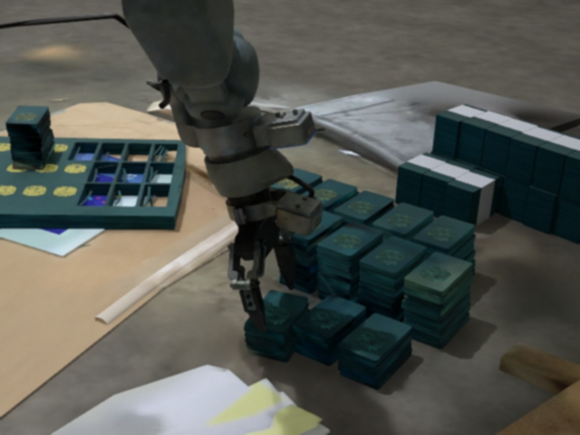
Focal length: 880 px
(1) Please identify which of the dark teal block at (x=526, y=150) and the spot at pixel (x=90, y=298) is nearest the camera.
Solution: Looks like the spot at pixel (x=90, y=298).
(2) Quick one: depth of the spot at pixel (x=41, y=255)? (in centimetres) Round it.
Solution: It's roughly 123 cm from the lens.
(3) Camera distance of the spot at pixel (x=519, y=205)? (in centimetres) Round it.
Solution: 137 cm, roughly.
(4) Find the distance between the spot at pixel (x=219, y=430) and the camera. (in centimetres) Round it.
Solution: Roughly 90 cm.
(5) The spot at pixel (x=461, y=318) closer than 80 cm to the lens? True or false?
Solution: false
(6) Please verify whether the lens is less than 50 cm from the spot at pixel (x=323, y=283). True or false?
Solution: false
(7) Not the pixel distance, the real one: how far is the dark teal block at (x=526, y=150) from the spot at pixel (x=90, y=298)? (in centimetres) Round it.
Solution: The distance is about 68 cm.
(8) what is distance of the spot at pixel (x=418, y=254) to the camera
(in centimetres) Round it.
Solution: The depth is 110 cm.
